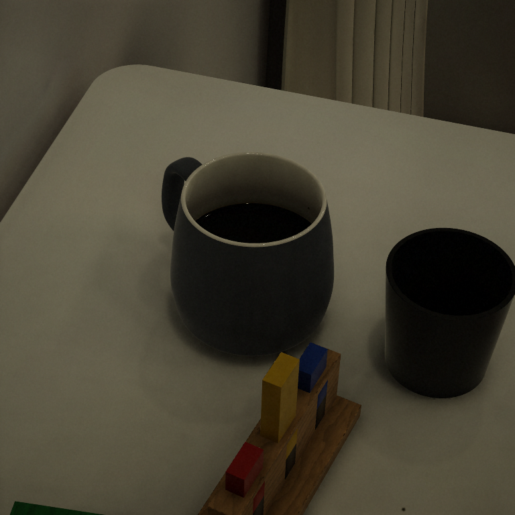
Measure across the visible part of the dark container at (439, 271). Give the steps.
True size: about 9.3 cm
Opposite edges: (448, 397), (451, 228)
Size in the image = sqrt((451 - 448)^2 + (397 - 228)^2) = 169 px
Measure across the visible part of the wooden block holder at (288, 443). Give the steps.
True size: about 4.5 cm
Opposite edges: (254, 427), (331, 464)
Size in the image = sqrt((331 - 254)^2 + (464 - 427)^2) = 85 px
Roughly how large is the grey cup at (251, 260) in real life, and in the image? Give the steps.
True size: about 11.5 cm
Opposite edges: (239, 152), (262, 355)
Size in the image = sqrt((262 - 239)^2 + (355 - 152)^2) = 204 px
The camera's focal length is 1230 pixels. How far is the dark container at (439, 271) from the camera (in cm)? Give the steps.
Depth = focal length * true size / size in the image = 1230 * 9.3 / 169 = 67.7 cm
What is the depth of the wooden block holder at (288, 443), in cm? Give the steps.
Depth = focal length * true size / size in the image = 1230 * 4.5 / 85 = 65.1 cm
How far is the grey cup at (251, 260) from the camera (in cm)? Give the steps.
Depth = focal length * true size / size in the image = 1230 * 11.5 / 204 = 69.3 cm
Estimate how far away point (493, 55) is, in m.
1.87
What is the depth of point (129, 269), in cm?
74.7
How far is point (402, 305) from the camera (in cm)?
64.0
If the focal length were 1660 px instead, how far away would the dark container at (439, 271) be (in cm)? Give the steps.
Depth = focal length * true size / size in the image = 1660 * 9.3 / 169 = 91.3 cm
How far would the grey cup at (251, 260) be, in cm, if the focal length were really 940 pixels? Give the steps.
Depth = focal length * true size / size in the image = 940 * 11.5 / 204 = 53.0 cm
